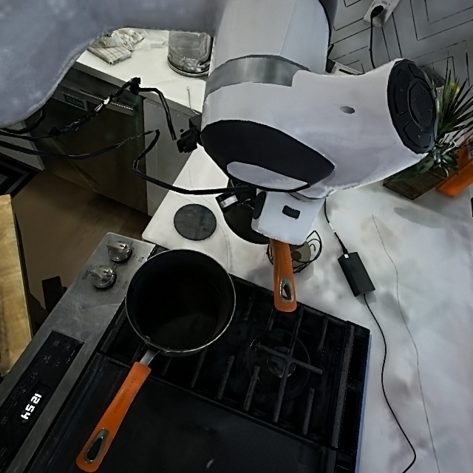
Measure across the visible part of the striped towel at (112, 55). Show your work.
Real span ≈ 11.9 cm
Endpoints: (94, 55), (131, 55)
Span in pixels = 131 − 94 = 37 px
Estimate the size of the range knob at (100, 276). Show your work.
Real span ≈ 5.1 cm
Endpoints: (91, 276), (115, 276)
Span in pixels = 115 − 91 = 24 px
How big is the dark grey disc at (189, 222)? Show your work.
Real span ≈ 11.0 cm
Endpoints: (173, 222), (216, 222)
Span in pixels = 216 − 173 = 43 px
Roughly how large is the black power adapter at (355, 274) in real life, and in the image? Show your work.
Real span ≈ 11.4 cm
Endpoints: (345, 253), (365, 294)
Span in pixels = √((365 − 345)² + (294 − 253)²) = 46 px
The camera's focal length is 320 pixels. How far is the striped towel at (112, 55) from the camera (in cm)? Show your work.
Distance = focal length × real span / span in pixels = 320 × 11.9 / 37 = 102.9 cm
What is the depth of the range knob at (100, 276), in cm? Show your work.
Distance = focal length × real span / span in pixels = 320 × 5.1 / 24 = 68.0 cm
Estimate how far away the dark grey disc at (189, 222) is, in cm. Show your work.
Distance = focal length × real span / span in pixels = 320 × 11.0 / 43 = 81.9 cm
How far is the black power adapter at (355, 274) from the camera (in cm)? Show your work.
Distance = focal length × real span / span in pixels = 320 × 11.4 / 46 = 79.3 cm
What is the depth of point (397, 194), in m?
1.050
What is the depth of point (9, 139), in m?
1.590
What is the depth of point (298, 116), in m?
0.219
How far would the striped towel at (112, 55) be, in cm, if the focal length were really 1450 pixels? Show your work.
Distance = focal length × real span / span in pixels = 1450 × 11.9 / 37 = 466.4 cm
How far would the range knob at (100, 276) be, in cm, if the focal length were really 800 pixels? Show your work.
Distance = focal length × real span / span in pixels = 800 × 5.1 / 24 = 170.0 cm
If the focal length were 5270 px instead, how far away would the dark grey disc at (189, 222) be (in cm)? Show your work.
Distance = focal length × real span / span in pixels = 5270 × 11.0 / 43 = 1348.1 cm
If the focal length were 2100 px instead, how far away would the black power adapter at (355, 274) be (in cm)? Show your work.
Distance = focal length × real span / span in pixels = 2100 × 11.4 / 46 = 520.4 cm
